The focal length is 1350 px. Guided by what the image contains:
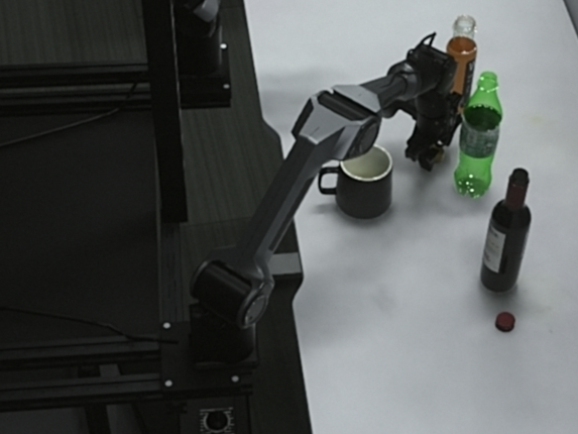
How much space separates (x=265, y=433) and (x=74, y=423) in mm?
637

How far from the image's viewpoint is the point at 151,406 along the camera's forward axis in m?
2.47

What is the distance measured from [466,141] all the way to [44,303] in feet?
2.29

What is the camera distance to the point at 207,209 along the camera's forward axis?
3.21m

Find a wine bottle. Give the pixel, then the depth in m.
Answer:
(497,273), 2.036 m

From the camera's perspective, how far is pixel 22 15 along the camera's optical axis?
12.082ft

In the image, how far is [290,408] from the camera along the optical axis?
111.23 inches

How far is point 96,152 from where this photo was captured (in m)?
2.29

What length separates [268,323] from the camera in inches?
117.28

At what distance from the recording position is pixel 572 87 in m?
2.40

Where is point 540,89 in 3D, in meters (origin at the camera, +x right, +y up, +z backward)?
(0.447, 0.228, -2.398)

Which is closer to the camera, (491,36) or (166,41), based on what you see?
(166,41)

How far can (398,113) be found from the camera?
2.35 meters

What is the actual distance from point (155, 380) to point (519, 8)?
1072 millimetres

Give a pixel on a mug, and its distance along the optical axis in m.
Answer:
[363, 173], 2.219 m

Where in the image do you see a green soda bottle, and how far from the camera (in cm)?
(477, 152), 212.8 cm

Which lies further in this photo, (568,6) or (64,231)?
(568,6)

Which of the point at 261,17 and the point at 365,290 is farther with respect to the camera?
the point at 261,17

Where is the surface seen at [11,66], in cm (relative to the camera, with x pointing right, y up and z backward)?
(-48.0, 26.1, -239.6)

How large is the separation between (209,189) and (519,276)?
1.29 m
